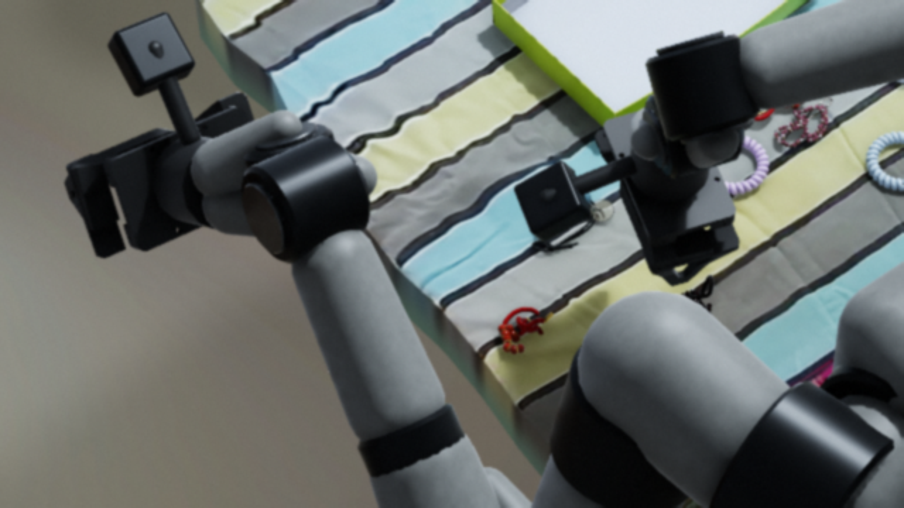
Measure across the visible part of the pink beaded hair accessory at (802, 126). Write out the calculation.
Real size: about 4.5 cm
Endpoints: (775, 137), (827, 117)
Size in the image = sqrt((827 - 775)^2 + (137 - 117)^2) = 56 px
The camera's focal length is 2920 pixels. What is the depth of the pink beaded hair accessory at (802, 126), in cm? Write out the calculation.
Depth = focal length * real size / size in the image = 2920 * 4.5 / 56 = 234.6 cm
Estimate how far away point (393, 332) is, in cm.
176.3
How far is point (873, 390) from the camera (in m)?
1.539
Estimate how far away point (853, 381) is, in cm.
154.6
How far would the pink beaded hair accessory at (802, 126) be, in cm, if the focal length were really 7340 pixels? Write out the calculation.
Depth = focal length * real size / size in the image = 7340 * 4.5 / 56 = 589.8 cm
